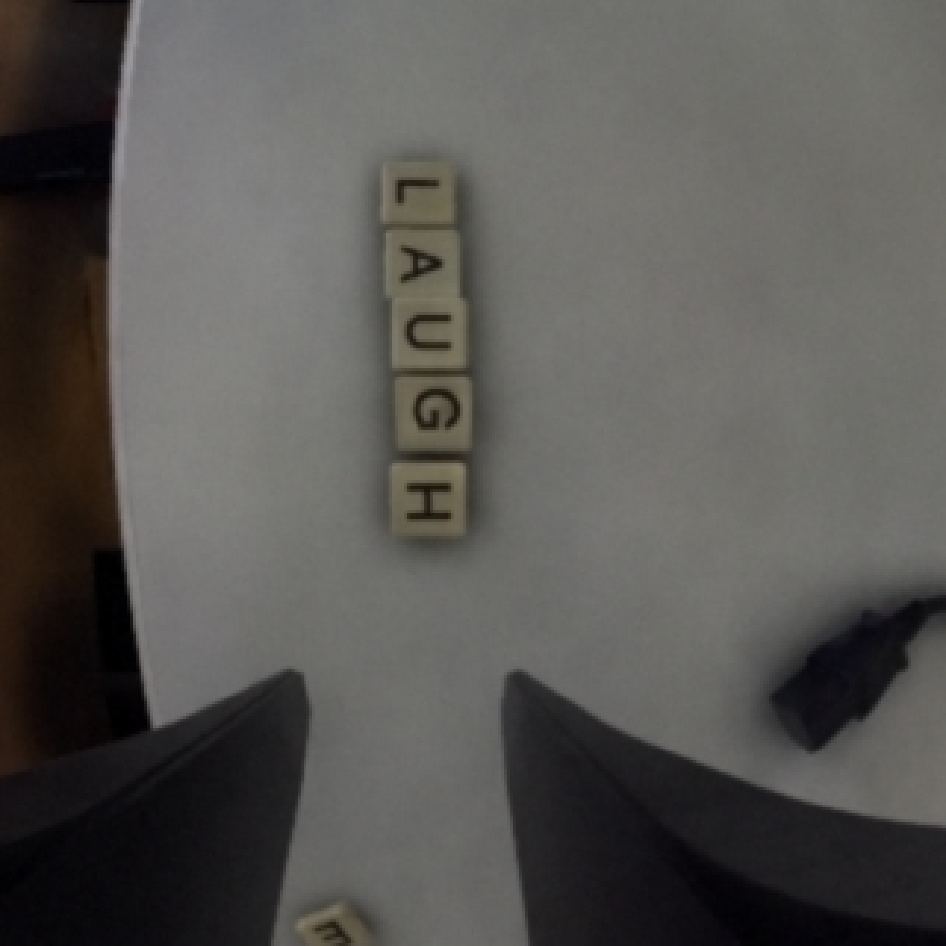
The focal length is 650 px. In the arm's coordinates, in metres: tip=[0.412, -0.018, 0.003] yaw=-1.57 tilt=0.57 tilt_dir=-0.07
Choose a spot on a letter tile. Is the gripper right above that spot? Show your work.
Letter tile: at (414, 272)
Where the gripper would land: (402, 595)
Gap right in the image ≈ 0.003 m
Gap up in the image ≈ 0.083 m
Image right, in the arm's axes = (cos(yaw), sin(yaw)) = (cos(-1.57), sin(-1.57)) = (0.001, -1.000)
Image up, in the arm's axes = (-sin(yaw), cos(yaw)) = (1.000, 0.001)
Move = gap right × image right + gap up × image up = 0.003 × (0.001, -1.000) + 0.083 × (1.000, 0.001) = (0.083, -0.003) m
Target = tip + move = (0.412, -0.018) + (0.083, -0.003) = (0.495, -0.021) m
Distance to move = √(0.083² + (-0.003)²) = 0.083 m
Lined up (within 0.02 m)? 0.083 ≥ 0.02, so no
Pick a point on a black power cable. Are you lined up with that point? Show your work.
Black power cable: at (856, 670)
Where the gripper would land: (402, 595)
Gap right in the image ≈ 0.130 m
Gap up in the image ≈ -0.022 m
Image right, in the arm's axes = (cos(yaw), sin(yaw)) = (cos(-1.57), sin(-1.57)) = (0.001, -1.000)
Image up, in the arm's axes = (-sin(yaw), cos(yaw)) = (1.000, 0.001)
Move = gap right × image right + gap up × image up = 0.130 × (0.001, -1.000) + (-0.022) × (1.000, 0.001) = (-0.022, -0.130) m
Target = tip + move = (0.412, -0.018) + (-0.022, -0.130) = (0.390, -0.148) m
Distance to move = √((-0.022)² + (-0.130)²) = 0.132 m
Lined up (within 0.02 m)? 0.132 ≥ 0.02, so no
